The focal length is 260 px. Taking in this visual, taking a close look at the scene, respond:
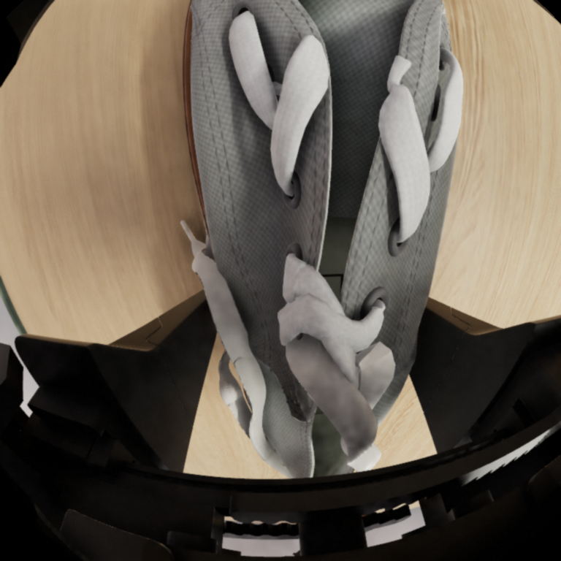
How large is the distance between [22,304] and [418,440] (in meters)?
0.443

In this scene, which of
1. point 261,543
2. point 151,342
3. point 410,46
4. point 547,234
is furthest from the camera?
point 261,543

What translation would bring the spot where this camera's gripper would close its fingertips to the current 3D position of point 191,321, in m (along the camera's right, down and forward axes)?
(-0.036, 0.006, -0.033)

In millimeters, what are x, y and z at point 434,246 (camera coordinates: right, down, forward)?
(42, -9, 63)

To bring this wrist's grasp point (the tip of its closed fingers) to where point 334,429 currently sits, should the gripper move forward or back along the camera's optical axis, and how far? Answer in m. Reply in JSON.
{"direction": "forward", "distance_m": 0.018}

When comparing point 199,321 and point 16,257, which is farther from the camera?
point 16,257

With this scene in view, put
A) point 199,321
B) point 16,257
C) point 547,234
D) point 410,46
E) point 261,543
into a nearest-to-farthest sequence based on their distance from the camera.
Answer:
point 410,46, point 199,321, point 547,234, point 16,257, point 261,543

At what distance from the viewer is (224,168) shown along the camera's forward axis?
6.4 centimetres

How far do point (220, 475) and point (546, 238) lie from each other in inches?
17.66

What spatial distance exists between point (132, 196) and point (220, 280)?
0.088m

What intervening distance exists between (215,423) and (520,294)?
0.285 metres

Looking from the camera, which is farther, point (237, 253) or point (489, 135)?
point (489, 135)

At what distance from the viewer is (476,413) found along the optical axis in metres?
0.052

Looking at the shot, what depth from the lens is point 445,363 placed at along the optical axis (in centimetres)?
6.8

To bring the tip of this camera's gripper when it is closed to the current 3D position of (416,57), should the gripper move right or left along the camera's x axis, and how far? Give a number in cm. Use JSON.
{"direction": "right", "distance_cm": 1.9}

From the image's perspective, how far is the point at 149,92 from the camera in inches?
3.74

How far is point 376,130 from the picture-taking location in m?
0.065

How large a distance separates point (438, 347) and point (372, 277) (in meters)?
0.044

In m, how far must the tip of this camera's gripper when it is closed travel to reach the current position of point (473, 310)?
0.135

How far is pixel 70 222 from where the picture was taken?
12.7cm

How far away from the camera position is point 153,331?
66 millimetres

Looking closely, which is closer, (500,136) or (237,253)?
(237,253)

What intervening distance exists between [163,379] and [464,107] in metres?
0.174

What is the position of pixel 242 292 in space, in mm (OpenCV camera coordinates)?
(-11, 3, 75)

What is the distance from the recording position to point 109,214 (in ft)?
0.412

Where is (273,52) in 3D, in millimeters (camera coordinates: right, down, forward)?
(-2, -52, 44)

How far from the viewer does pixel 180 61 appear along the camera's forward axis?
88 mm
